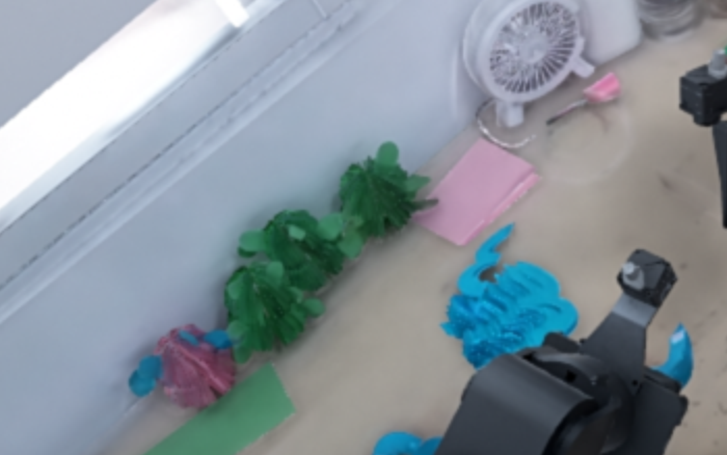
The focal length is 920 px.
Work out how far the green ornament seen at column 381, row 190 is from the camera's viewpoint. Approximately 0.889 metres
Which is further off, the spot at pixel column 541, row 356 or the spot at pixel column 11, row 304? The spot at pixel column 11, row 304
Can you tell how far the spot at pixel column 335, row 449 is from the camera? Approximately 0.843 metres
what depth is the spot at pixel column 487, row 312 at Approximately 0.839 metres
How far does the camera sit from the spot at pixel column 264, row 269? Approximately 0.880 metres
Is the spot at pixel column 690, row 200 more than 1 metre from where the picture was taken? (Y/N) N
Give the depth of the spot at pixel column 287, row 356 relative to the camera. Approximately 0.924 metres
